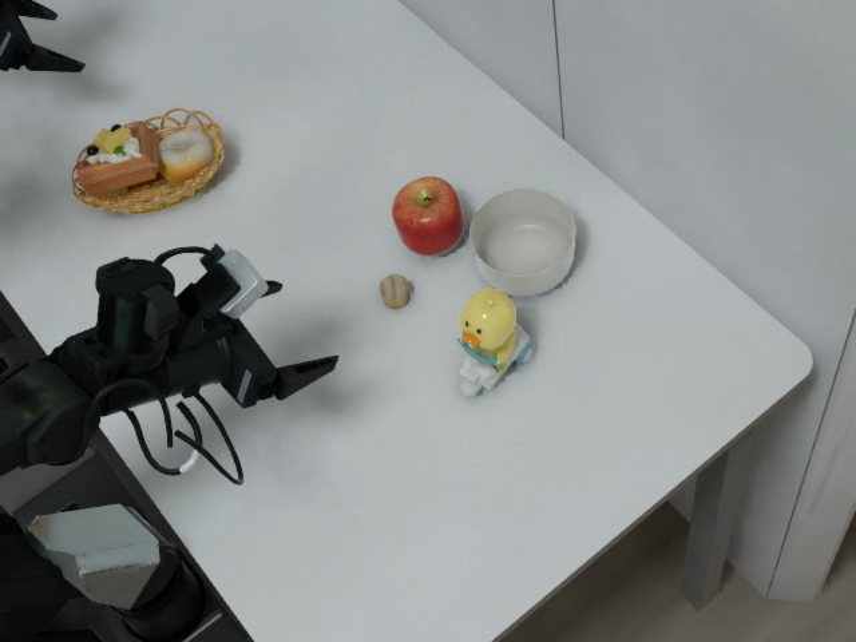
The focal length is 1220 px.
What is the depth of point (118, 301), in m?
0.933
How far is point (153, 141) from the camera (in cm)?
139.5
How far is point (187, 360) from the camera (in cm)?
101.1
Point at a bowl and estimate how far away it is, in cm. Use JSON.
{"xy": [516, 233], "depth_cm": 132.8}
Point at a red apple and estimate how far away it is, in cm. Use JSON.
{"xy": [428, 220], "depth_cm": 127.1}
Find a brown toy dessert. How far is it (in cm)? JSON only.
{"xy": [117, 166], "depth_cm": 135.7}
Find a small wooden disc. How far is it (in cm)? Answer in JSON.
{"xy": [389, 285], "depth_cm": 129.4}
